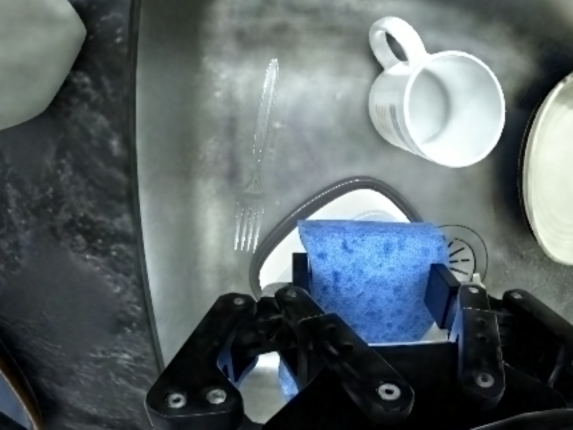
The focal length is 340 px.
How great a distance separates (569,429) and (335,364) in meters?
0.056

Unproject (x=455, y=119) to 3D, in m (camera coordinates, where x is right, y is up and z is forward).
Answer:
(0.149, 0.087, 0.269)

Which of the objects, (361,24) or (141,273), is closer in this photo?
(141,273)

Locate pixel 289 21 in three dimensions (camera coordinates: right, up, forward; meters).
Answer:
(0.002, 0.170, 0.266)

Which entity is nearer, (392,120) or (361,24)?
(392,120)

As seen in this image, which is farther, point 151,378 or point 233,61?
point 233,61

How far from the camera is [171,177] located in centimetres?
23.2

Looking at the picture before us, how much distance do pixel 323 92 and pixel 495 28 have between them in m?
0.184

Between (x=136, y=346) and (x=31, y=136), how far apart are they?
146 mm

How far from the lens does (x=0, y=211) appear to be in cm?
16.7

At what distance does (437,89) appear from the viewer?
276 mm

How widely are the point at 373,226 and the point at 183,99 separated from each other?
17.6 centimetres

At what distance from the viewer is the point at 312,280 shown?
0.493 ft

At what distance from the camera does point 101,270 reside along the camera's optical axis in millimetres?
179

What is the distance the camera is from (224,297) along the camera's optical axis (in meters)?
0.115

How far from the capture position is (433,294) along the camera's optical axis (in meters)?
0.141

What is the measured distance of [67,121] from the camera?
15.1cm
